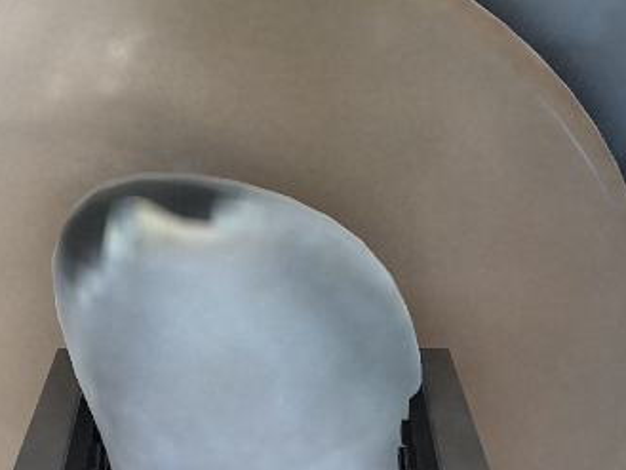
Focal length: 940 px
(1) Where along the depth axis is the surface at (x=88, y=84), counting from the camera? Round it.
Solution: roughly 5 in
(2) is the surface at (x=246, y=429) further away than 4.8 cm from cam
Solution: yes
